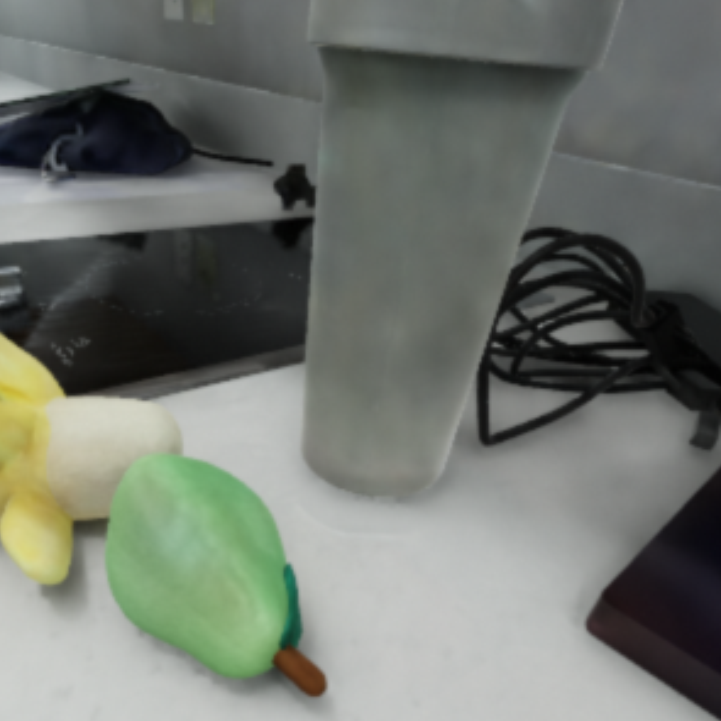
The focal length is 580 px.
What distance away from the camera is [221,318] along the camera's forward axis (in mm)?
434

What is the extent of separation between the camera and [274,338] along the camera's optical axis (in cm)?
41.5

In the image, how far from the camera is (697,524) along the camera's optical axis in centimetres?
26.3

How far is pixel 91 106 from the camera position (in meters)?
0.804

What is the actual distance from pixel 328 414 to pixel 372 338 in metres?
0.044

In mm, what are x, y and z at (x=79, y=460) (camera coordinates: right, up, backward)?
(-106, -40, -200)

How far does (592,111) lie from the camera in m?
0.632

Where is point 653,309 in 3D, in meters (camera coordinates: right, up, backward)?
(0.169, 0.019, -0.393)

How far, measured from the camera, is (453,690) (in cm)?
18.3

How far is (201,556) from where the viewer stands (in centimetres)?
16.4

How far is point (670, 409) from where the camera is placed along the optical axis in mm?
409
